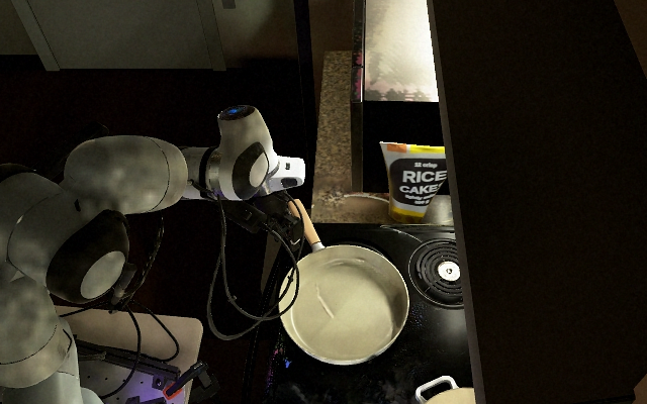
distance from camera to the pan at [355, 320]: 1.37 m.
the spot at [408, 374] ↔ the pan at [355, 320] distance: 0.16 m.
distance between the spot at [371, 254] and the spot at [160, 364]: 0.53 m.
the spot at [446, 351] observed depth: 1.33 m.
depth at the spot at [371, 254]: 1.42 m.
